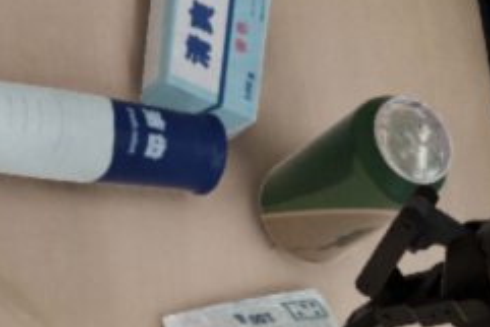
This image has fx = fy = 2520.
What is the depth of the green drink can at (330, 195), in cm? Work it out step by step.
Physical span ≈ 12.2 cm
Opposite edges: (270, 237), (440, 119)
Span in the image = √((440 − 270)² + (237 − 119)²) = 207 px
Depth = focal length × physical span ÷ span in the image = 2520 × 12.2 ÷ 207 = 148.5 cm
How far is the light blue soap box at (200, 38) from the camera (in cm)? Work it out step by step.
Physical span ≈ 6.8 cm
Opposite edges: (148, 33), (264, 46)
Span in the image = √((264 − 148)² + (46 − 33)²) = 117 px
Depth = focal length × physical span ÷ span in the image = 2520 × 6.8 ÷ 117 = 146.5 cm
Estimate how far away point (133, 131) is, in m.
1.363
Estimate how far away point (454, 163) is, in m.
1.561
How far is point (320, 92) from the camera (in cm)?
151.8
